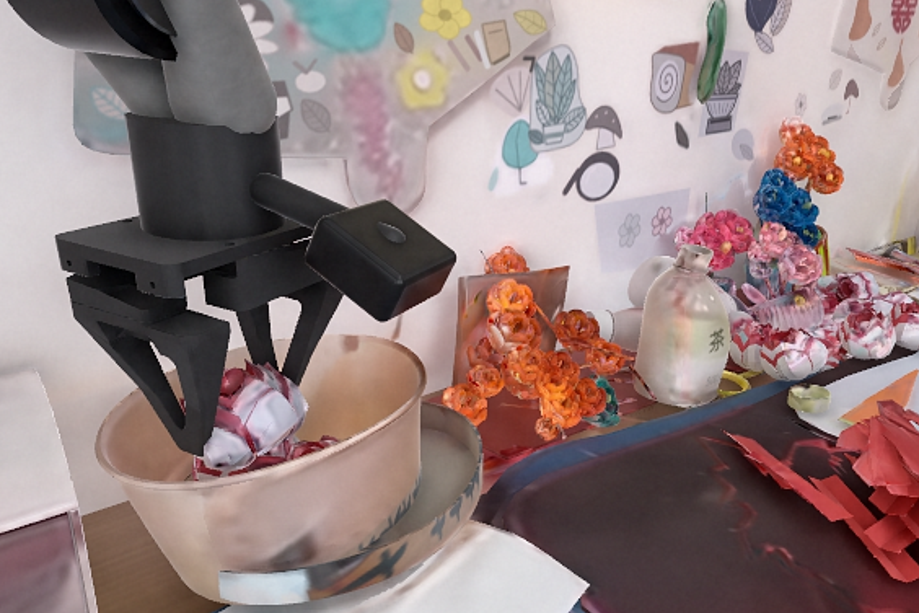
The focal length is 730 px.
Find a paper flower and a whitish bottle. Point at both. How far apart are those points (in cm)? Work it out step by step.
Paper flower: at (240, 418), depth ≈ 33.1 cm
Whitish bottle: at (698, 344), depth ≈ 56.5 cm
Offset across the image ≈ 25.3 cm
Depth offset = 56.5 - 33.1 = 23.4 cm
Straight-line distance = √(offset across the image² + depth offset²) = √(25.3² + 23.4²) = 34.5 cm
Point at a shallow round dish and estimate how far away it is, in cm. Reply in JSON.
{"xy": [439, 489], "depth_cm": 40.2}
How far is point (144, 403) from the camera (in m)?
0.39
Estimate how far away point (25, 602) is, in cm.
28.4
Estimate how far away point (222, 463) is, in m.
0.33
